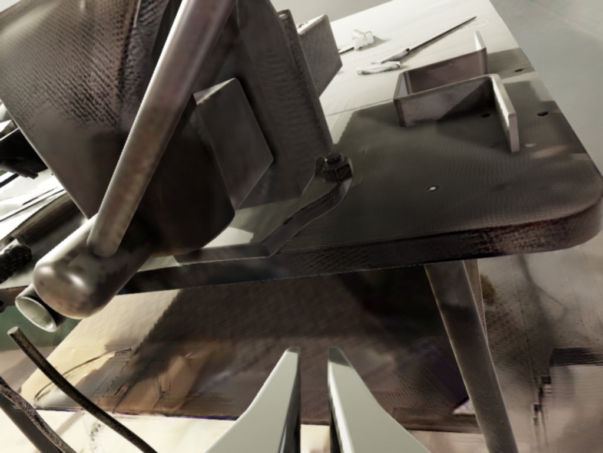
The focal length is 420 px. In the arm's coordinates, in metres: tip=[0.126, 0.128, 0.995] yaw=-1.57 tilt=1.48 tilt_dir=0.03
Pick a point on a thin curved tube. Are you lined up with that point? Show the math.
Thin curved tube: at (15, 398)
Going straight down, the gripper lands: below the image
Gap right in the image ~ -0.350 m
Gap up in the image ~ 0.190 m
Image right, in the arm's axes = (cos(yaw), sin(yaw)) = (cos(-1.57), sin(-1.57)) = (0.001, -1.000)
Image up, in the arm's axes = (-sin(yaw), cos(yaw)) = (1.000, 0.001)
Move = gap right * image right + gap up * image up = -0.350 * (0.001, -1.000) + 0.190 * (1.000, 0.001) = (0.190, 0.350) m
New position = tip + move = (0.126, 0.128) + (0.190, 0.350) = (0.316, 0.478) m
Distance to move = sqrt(0.190**2 + 0.350**2) = 0.398 m
Lined up (within 0.02 m)? 0.398 >= 0.02, so no
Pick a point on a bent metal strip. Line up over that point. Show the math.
Bent metal strip: at (416, 97)
Going straight down, the gripper lands: below the image
Gap right in the image ~ 0.083 m
Gap up in the image ~ 0.261 m
Image right, in the arm's axes = (cos(yaw), sin(yaw)) = (cos(-1.57), sin(-1.57)) = (0.001, -1.000)
Image up, in the arm's axes = (-sin(yaw), cos(yaw)) = (1.000, 0.001)
Move = gap right * image right + gap up * image up = 0.083 * (0.001, -1.000) + 0.261 * (1.000, 0.001) = (0.261, -0.083) m
New position = tip + move = (0.126, 0.128) + (0.261, -0.083) = (0.387, 0.045) m
Distance to move = sqrt(0.261**2 + (-0.083)**2) = 0.274 m
Lined up before moving (within 0.02 m)? 0.274 >= 0.02, so no
